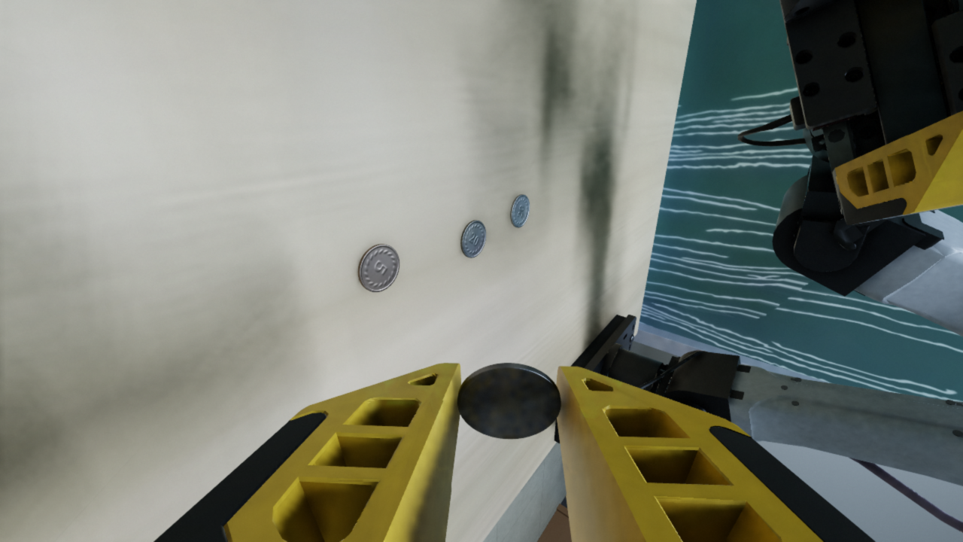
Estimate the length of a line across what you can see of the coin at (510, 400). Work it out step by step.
True size ≈ 2.4 cm
Opposite edges: (457, 400), (561, 400)
Size in the image = 561 - 457 = 104 px
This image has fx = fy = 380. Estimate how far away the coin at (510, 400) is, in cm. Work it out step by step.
Distance = focal length × true size / size in the image = 380 × 2.4 / 104 = 8.8 cm
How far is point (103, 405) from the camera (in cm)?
11.7
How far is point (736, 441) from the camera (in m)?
0.06
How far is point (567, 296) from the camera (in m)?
0.40
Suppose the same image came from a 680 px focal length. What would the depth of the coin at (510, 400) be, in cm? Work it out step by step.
Distance = focal length × true size / size in the image = 680 × 2.4 / 104 = 15.7 cm
